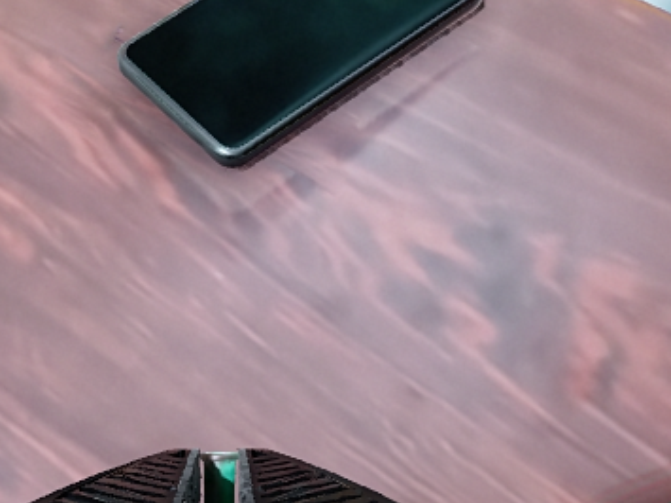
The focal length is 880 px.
### the depth at the black phone at column 189, row 67?
360 millimetres

### depth from camera for pixel column 365, row 428
306 millimetres

### What is the true 3D distance from the black phone at column 189, row 67 to pixel column 365, row 428?
163 millimetres

### I need to know: is pixel column 632, row 161 nearer the camera than pixel column 619, row 424 is? Reply YES or NO.
NO

### Tell me the distance from the viewpoint to pixel column 516, row 137.
374 millimetres

### Range to pixel column 99, row 191?
339 millimetres

